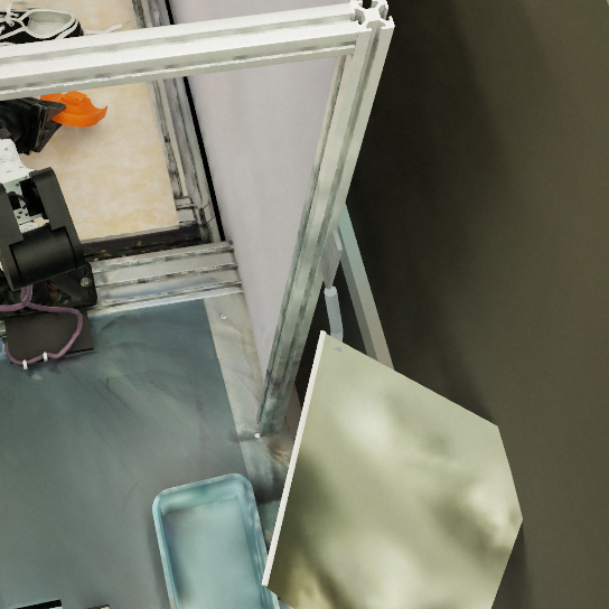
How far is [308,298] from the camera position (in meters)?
1.44

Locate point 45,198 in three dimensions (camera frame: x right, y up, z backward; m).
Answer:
(-0.304, 0.124, -1.491)

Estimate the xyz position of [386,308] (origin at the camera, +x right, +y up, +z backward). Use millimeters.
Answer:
(120, -5, -1877)

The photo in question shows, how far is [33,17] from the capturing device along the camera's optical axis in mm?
2039

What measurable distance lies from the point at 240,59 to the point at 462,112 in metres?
0.49

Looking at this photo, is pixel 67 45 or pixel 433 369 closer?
pixel 67 45

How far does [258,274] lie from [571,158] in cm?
66.8

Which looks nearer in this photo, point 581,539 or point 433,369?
point 581,539

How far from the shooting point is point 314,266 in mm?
1375

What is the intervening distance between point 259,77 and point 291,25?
523 millimetres

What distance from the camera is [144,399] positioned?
183.0 centimetres

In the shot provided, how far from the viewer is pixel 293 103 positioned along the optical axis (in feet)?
4.33

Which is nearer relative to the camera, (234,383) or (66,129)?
(234,383)

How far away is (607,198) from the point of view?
1.11m

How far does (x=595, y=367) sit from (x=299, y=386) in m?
1.48

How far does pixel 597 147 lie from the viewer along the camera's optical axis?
1111mm

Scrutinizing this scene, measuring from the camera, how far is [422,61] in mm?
1524
